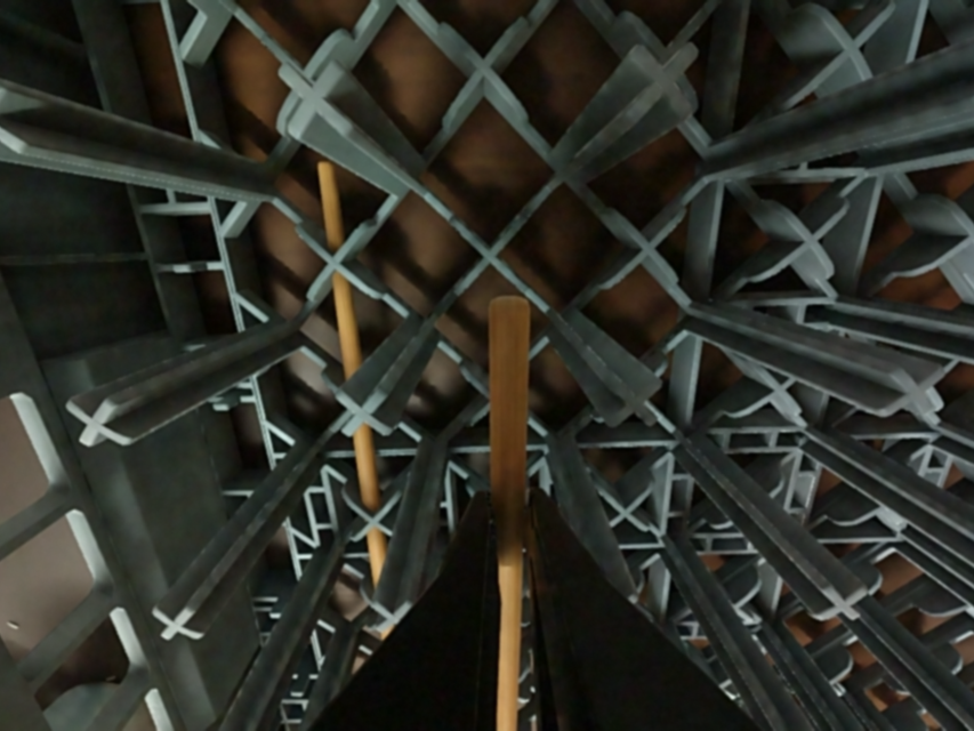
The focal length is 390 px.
You point straight at the grey dishwasher rack seen at (81,303) after moving 0.140 meters left and 0.035 meters up.
The forward offset of the grey dishwasher rack seen at (81,303) from the gripper's fingertips along the gripper's pointing direction is 0.057 meters.
